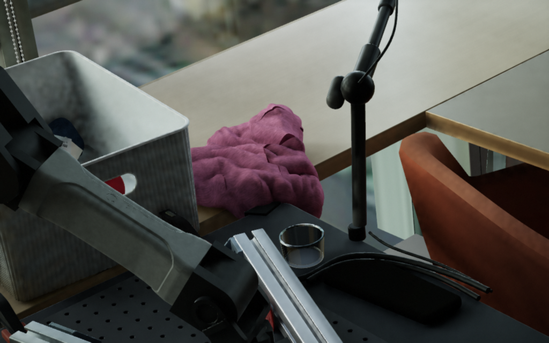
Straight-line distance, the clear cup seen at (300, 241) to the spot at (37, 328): 0.37 m.
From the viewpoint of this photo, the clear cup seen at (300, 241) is 1.90 m away.
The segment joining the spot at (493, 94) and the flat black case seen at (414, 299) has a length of 0.63 m.
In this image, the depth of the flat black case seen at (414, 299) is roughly 1.74 m.
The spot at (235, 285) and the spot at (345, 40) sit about 1.06 m from each other.
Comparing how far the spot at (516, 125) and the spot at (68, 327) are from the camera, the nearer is the spot at (68, 327).
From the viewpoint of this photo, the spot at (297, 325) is 1.65 m away.
